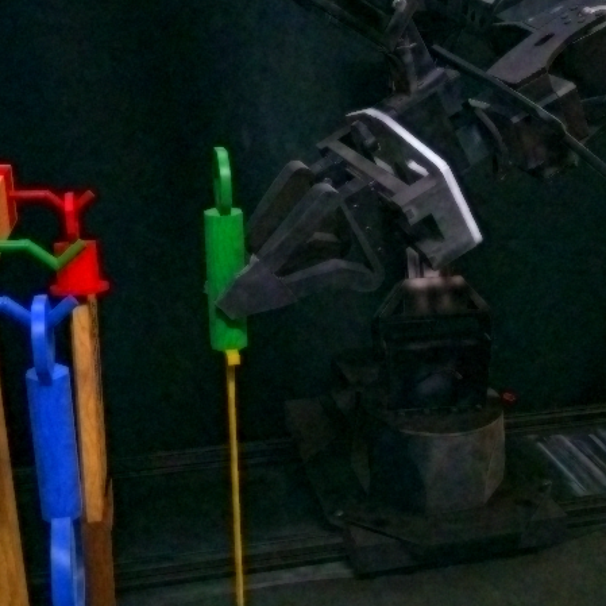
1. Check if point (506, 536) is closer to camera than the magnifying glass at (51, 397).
no
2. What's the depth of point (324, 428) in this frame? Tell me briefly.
Close to 85.4 cm.
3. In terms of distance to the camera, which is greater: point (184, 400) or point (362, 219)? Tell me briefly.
Point (184, 400).
